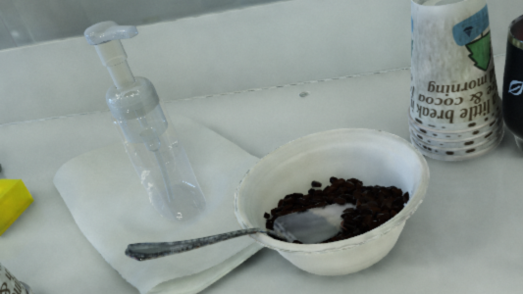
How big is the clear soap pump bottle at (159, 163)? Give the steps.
Actual size ≈ 10.9 cm
Edges: (139, 116), (185, 222)
Apparent size = √((185 − 139)² + (222 − 116)²) = 116 px
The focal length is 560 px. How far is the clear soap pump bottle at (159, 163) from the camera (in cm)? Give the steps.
Distance = focal length × actual size / apparent size = 560 × 10.9 / 116 = 52.6 cm
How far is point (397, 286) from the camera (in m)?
0.42
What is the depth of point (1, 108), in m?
0.81
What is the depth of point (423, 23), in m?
0.47
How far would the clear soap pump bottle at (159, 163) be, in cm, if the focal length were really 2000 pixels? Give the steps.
Distance = focal length × actual size / apparent size = 2000 × 10.9 / 116 = 187.9 cm
